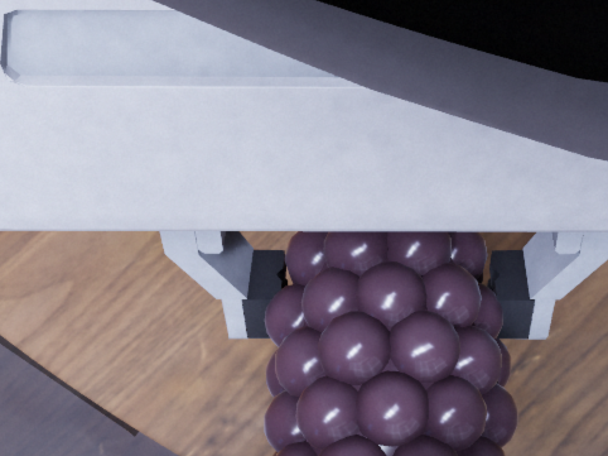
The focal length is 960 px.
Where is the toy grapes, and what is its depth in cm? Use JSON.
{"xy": [380, 445], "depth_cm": 21.3}
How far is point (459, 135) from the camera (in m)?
0.188
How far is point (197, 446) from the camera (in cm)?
39.9
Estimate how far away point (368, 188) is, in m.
0.198
